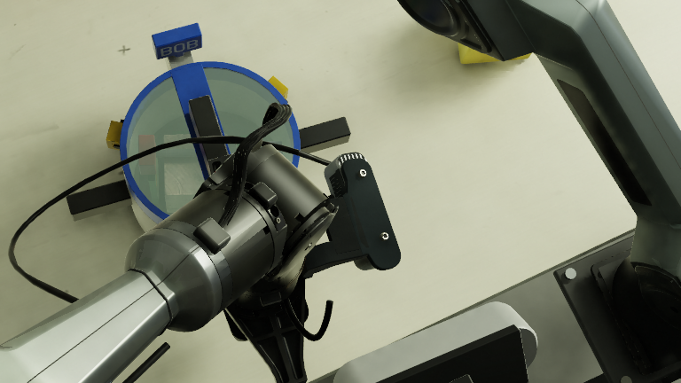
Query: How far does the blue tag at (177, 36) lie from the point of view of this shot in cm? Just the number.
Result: 95.8
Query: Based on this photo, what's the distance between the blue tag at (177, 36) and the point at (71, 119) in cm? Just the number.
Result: 14.6
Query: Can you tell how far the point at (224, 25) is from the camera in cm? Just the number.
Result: 108.6
